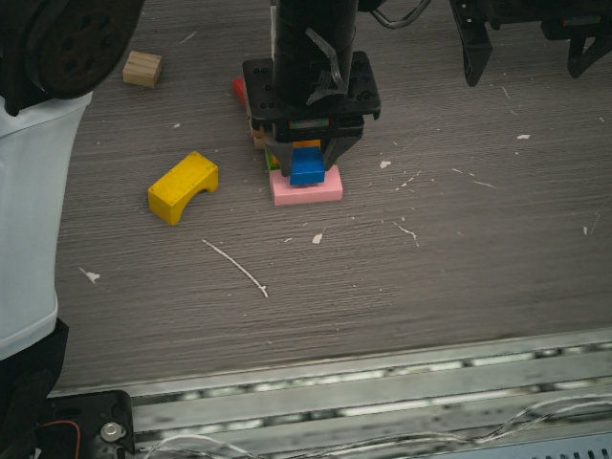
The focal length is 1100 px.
[request] What's the z-distance of the yellow block located at (164,203) from the camera?
[reply] Close to 0.922 meters.
[request] Looking at this photo, what's the depth of point (447,133)?
[reply] Somewhere near 1.023 meters.
[request] Straight-line distance, the small natural wood cube located at (144,74) to the blue block located at (310,163)?
[reply] Estimated: 0.201 meters.
[request] Distance of the blue block located at (310,163) from the lens?
[reply] Its depth is about 0.935 meters.
[request] Please tell me the depth of the small natural wood cube located at (144,74) as seen from the camera.
[reply] 1.029 meters.
[request] So how far away from us is point (72,128) in this picture?
[reply] Somewhere near 0.604 meters.
[request] Please tell me whether point (14,88) or point (221,74) is farther from the camera.
[reply] Point (221,74) sits farther back.
